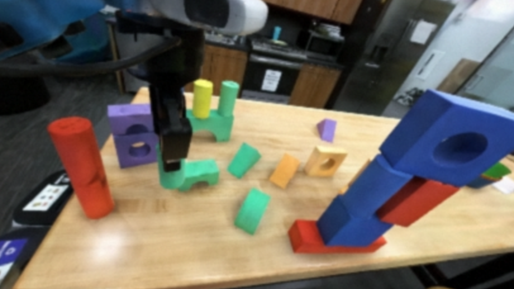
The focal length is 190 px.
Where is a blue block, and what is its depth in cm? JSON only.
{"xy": [486, 124], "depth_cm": 15.8}
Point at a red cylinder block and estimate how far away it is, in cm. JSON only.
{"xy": [80, 167], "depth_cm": 22.3}
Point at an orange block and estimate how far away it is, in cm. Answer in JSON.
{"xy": [332, 154], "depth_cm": 42.3}
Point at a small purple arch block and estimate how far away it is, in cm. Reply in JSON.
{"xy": [137, 115], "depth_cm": 31.7}
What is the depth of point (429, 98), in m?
0.175
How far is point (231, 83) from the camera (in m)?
0.426
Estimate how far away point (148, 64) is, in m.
0.157
